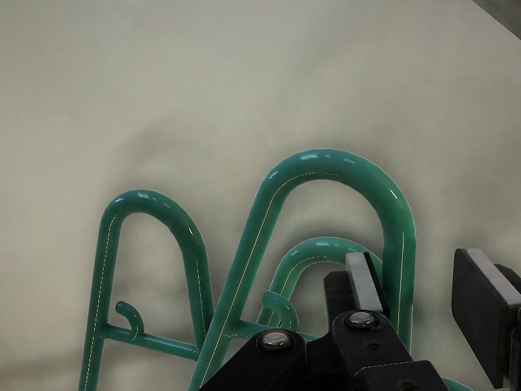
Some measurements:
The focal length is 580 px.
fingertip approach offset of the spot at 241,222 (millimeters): 48
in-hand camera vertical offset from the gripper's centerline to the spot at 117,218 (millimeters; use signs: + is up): +4
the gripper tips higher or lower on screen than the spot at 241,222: lower
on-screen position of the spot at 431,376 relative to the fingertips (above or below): below
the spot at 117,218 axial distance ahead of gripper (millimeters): 45
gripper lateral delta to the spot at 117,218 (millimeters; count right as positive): -95
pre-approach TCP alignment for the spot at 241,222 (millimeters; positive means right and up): [-51, +1]
